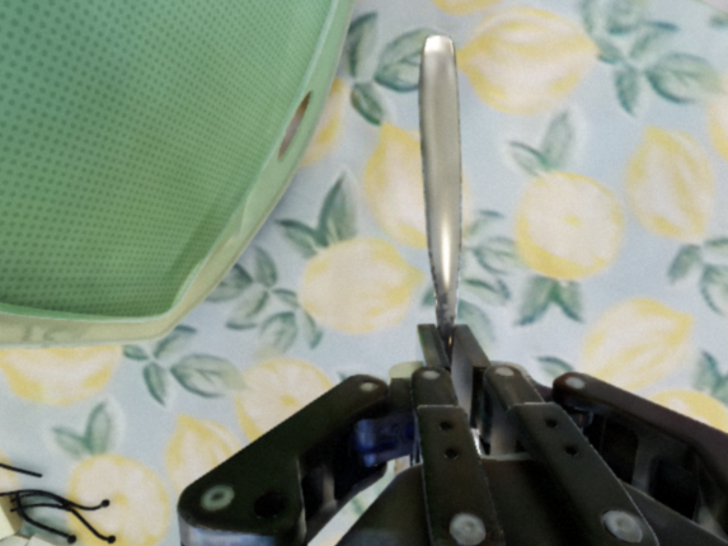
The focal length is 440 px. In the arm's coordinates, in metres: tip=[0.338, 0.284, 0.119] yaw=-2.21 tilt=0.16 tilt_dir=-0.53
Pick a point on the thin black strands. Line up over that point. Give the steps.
Thin black strands: pixel (69, 504)
Going straight down, the gripper lands at: (411, 290)
Gap right in the picture ≈ -0.240 m
Gap up in the picture ≈ -0.153 m
Picture right, in the arm's axes = (cos(yaw), sin(yaw)) = (cos(-2.21), sin(-2.21)) = (-0.597, -0.803)
Picture up, in the arm's axes = (-sin(yaw), cos(yaw)) = (0.803, -0.597)
Move = gap right × picture right + gap up × picture up = -0.240 × (-0.597, -0.803) + (-0.153) × (0.803, -0.597) = (0.020, 0.284) m
Target = tip + move = (0.338, 0.284) + (0.020, 0.284) = (0.358, 0.568) m
Distance to move = √(0.020² + 0.284²) = 0.285 m
Lined up to begin with (within 0.02 m)? 0.285 ≥ 0.02, so no
